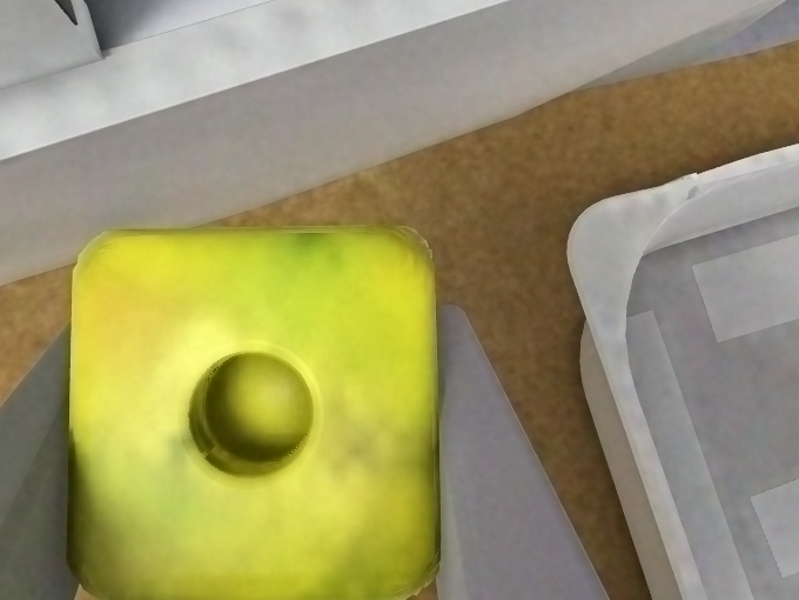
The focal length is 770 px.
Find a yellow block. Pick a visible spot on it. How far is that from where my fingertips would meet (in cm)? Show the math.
Where the fingertips would meet: at (274, 361), depth ≈ 9.7 cm
Yellow block: at (313, 398), depth ≈ 7.4 cm
Forward = object depth - fingertip depth = 7.4 - 9.7 = -2.3 cm
Right of the fingertips ≈ 0.6 cm
Down from the fingertips ≈ -0.1 cm
Straight-line distance = √(forward² + right² + down²) = √((-2.3)² + 0.6² + (-0.1)²) = 2.4 cm
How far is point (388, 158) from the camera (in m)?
0.421
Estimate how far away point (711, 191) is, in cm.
35.3
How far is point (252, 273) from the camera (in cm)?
7.5
